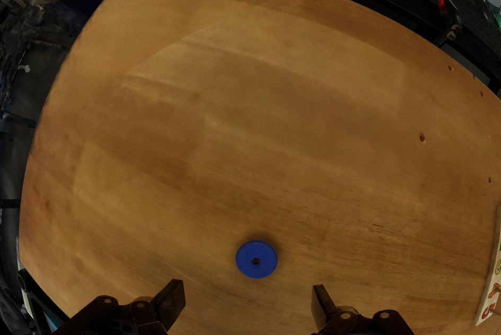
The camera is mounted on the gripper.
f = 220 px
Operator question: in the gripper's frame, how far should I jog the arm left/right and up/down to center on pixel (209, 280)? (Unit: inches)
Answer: Shift 1.7 inches left and 0.9 inches down.
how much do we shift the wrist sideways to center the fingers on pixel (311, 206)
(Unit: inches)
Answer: 2.1 inches right, approximately.
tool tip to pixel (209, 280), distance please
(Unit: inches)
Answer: Pixel (209, 280) is 2.9 inches away.
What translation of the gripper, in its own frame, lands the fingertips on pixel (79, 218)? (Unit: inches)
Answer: Shift 8.6 inches left, 0.8 inches up and 2.2 inches forward.
